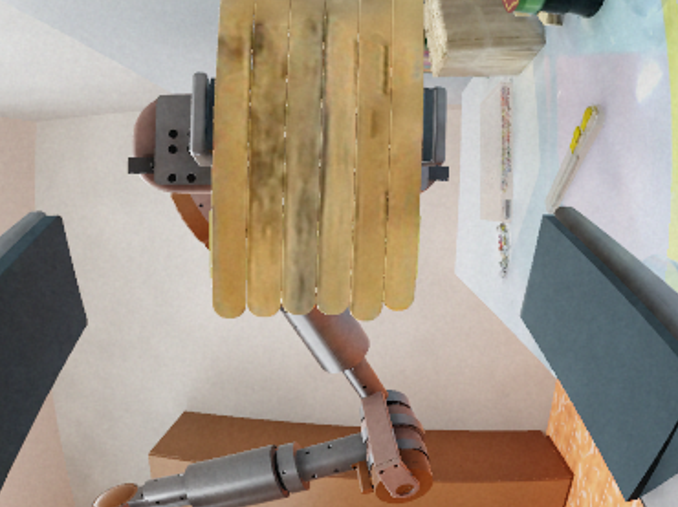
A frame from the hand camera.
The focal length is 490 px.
What's the depth of the surface at column 312, row 238 in this frame?
A: 62.3 cm B: 29.0 cm C: 13.5 cm D: 6.3 cm

C

Camera distance of the utility knife at pixel column 579, row 145?
A: 79.2 cm B: 36.1 cm

B

The bead organizer box at pixel column 492, row 194 and the popsicle stick panel at pixel column 336, row 242: which of them is farther from the lens?
A: the bead organizer box B: the popsicle stick panel

A

